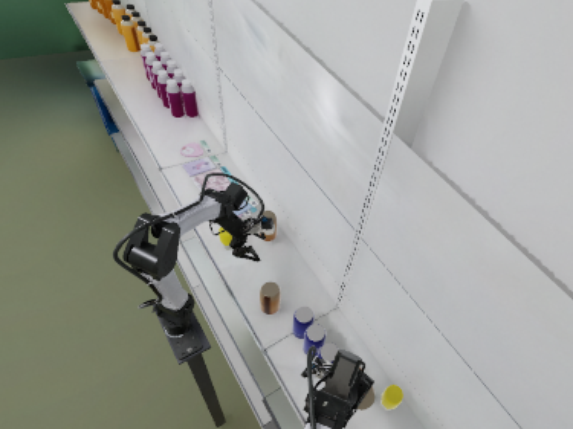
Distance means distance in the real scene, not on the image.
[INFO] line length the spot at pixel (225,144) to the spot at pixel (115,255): 97.0 cm
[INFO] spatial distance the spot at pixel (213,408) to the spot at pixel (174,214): 130.0 cm
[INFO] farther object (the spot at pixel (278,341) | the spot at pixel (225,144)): the spot at pixel (225,144)
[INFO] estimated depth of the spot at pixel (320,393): 72.2 cm
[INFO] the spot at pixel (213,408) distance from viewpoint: 188.8 cm
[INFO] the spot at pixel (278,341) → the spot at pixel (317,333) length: 16.5 cm
